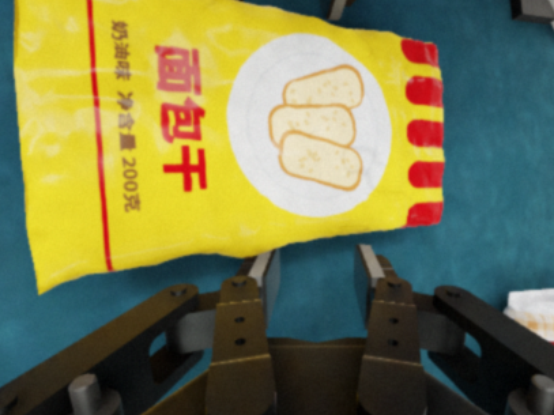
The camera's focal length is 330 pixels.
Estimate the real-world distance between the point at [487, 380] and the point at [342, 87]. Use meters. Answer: I'd say 0.118 m.
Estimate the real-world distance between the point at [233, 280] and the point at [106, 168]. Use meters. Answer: I'd say 0.054 m.
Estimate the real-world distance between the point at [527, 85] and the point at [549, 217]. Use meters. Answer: I'd say 0.112 m.
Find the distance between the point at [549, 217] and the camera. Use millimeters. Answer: It's about 252 mm away.
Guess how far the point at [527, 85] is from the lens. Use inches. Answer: Looks like 9.8 in.
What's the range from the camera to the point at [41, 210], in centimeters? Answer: I'd estimate 11.1 cm.
